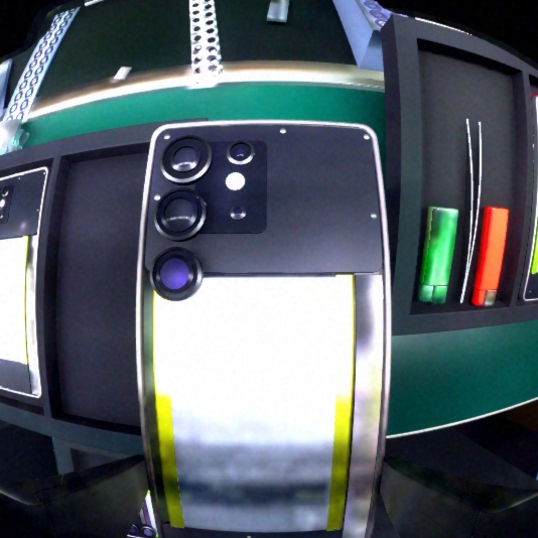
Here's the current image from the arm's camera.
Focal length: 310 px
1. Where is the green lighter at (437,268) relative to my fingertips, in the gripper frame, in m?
Right: 0.112 m; up: 0.080 m; forward: 0.085 m.
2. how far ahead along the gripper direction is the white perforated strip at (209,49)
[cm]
Roughly 11.5 cm.
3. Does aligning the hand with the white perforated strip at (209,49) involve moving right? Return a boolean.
False
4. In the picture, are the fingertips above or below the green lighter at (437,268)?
Below.
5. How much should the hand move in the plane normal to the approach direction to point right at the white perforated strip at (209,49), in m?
Left: 0.054 m; up: 0.289 m.
